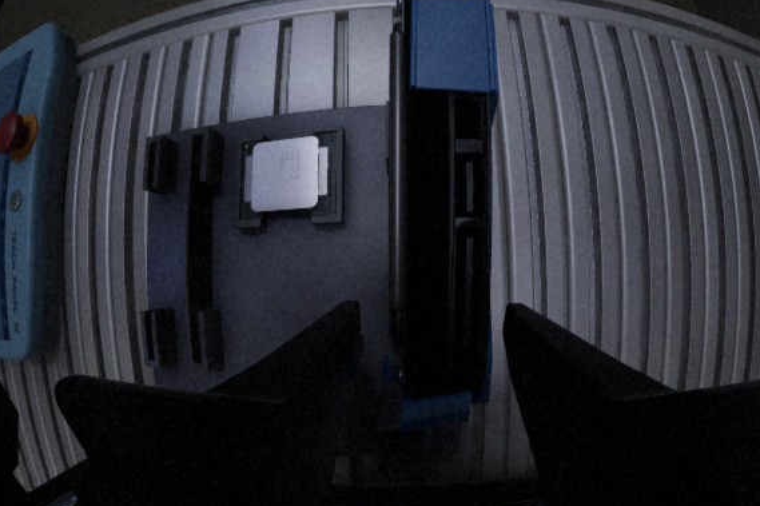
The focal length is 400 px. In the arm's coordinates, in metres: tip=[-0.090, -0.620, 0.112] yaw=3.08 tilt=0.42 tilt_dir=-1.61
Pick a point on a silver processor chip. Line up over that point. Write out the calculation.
Silver processor chip: pixel (301, 183)
Going straight down, the gripper lands at: (418, 293)
Error right in the picture ≈ -0.067 m
Error up in the picture ≈ 0.062 m
Picture right, in the arm's axes = (cos(yaw), sin(yaw)) = (cos(3.08), sin(3.08)) = (-0.998, 0.062)
Picture up, in the arm's axes = (-sin(yaw), cos(yaw)) = (-0.062, -0.998)
Move = error right · picture right + error up · picture up = -0.067 · (-0.998, 0.062) + 0.062 · (-0.062, -0.998) = (0.063, -0.066) m
Target = tip + move = (-0.090, -0.620) + (0.063, -0.066) = (-0.027, -0.686) m
Length of the move = √(0.063² + (-0.066)²) = 0.091 m
Lined up before moving (within 0.02 m)? 0.091 ≥ 0.02, so no
